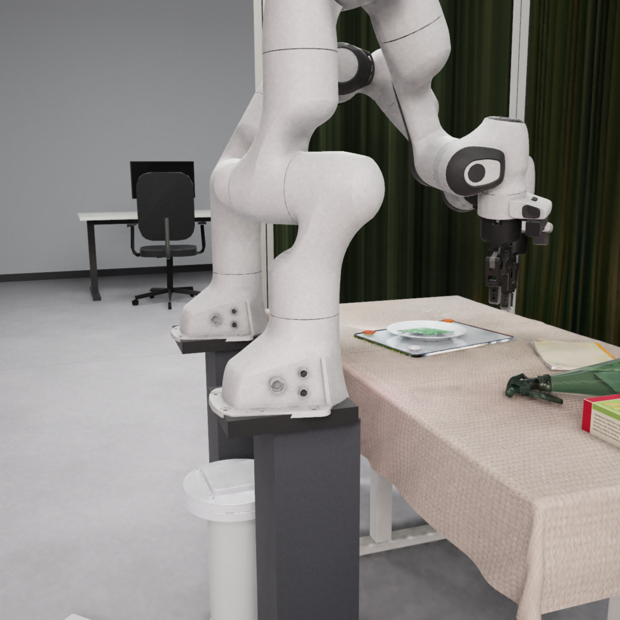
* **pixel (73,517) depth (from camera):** 7.3 feet
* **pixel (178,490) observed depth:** 7.9 feet
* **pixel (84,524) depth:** 7.1 feet
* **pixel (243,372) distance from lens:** 3.3 feet
